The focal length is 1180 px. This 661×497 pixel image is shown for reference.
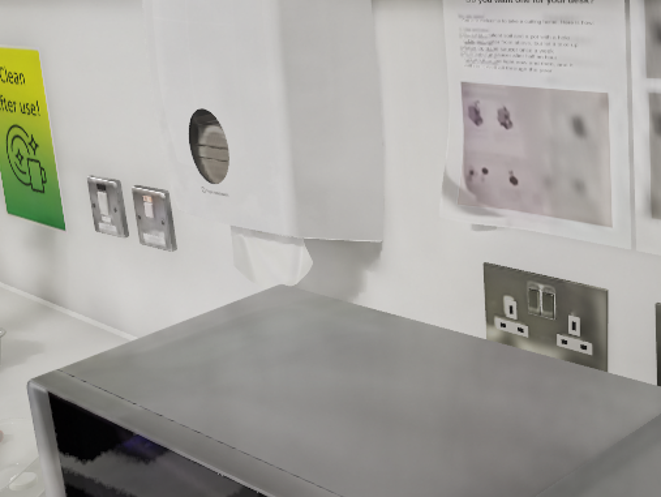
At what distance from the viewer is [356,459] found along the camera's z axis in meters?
0.797

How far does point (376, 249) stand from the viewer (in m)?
1.305

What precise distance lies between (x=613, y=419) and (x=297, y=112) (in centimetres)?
48.9

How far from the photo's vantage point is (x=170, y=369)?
0.970m

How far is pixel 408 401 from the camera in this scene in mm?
878

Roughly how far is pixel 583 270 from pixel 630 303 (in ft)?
0.176

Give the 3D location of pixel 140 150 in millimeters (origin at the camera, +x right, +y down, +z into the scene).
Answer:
(-263, -135, 1620)

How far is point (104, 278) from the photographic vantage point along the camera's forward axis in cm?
179.3

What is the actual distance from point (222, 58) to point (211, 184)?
0.480 feet

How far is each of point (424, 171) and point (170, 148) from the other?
0.980 feet

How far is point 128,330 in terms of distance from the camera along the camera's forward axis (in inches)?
70.05

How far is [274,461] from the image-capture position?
80.4 centimetres

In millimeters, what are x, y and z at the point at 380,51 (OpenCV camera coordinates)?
(51, -203, 1218)

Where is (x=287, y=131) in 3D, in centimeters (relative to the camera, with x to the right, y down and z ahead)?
(-4.3, -11.7, 117.6)

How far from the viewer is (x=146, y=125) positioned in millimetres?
1591

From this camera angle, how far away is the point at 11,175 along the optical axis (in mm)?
1944

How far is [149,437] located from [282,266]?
0.479 meters
